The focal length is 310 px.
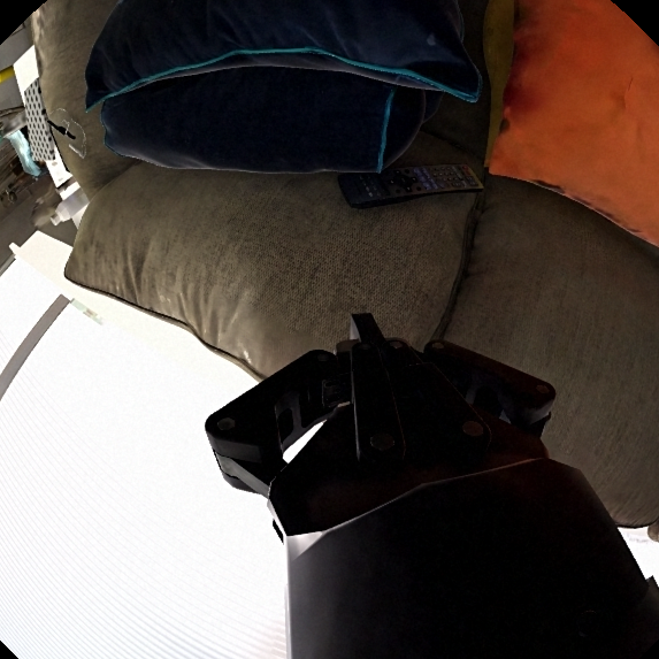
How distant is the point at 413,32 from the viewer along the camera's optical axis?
0.120m

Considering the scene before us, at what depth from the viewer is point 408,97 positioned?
219mm

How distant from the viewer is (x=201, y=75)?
0.226 meters

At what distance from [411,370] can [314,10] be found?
229 mm

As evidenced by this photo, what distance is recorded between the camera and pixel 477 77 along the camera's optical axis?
0.130 m

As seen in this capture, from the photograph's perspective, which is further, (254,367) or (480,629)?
(254,367)

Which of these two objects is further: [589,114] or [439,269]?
[439,269]

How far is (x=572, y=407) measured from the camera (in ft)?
0.922

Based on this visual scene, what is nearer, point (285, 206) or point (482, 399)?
point (482, 399)

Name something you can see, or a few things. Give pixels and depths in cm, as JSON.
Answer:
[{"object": "remote", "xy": [434, 181], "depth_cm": 33.4}]

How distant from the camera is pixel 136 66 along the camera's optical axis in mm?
185

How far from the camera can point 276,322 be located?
34.2 cm

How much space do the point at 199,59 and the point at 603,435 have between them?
0.599 m

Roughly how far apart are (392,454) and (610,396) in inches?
15.69

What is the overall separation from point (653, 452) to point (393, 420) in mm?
509

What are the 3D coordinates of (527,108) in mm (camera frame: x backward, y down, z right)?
(-204, -224, 197)

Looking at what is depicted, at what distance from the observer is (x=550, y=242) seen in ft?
1.050

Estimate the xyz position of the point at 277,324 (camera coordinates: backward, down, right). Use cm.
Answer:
(-34.2, -0.5, -5.8)
